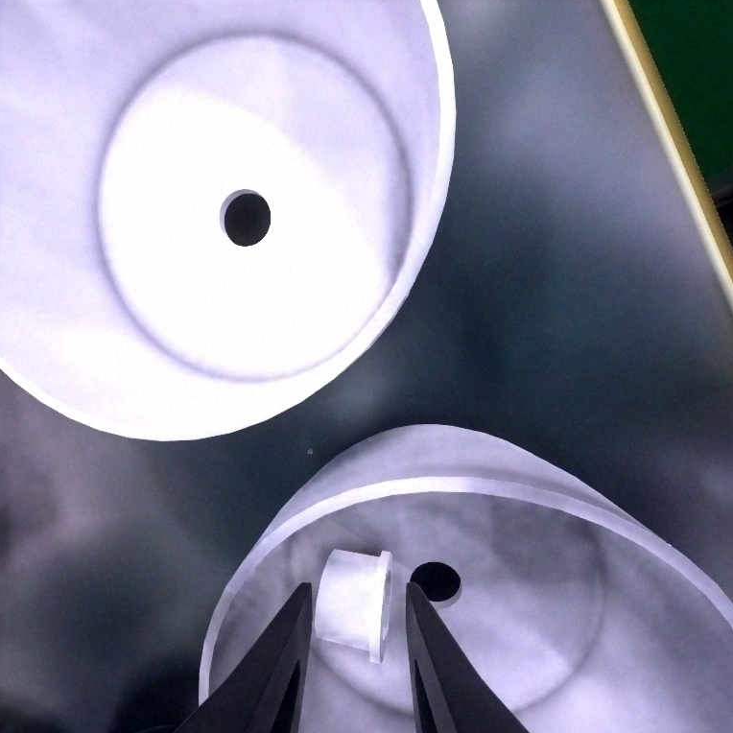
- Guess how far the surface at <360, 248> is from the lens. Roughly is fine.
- 8 centimeters
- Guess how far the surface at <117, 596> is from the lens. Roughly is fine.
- 13 centimeters
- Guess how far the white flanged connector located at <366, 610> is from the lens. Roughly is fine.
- 7 centimeters
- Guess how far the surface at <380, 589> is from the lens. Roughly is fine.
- 7 centimeters
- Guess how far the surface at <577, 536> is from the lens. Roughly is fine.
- 8 centimeters
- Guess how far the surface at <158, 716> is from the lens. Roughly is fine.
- 13 centimeters
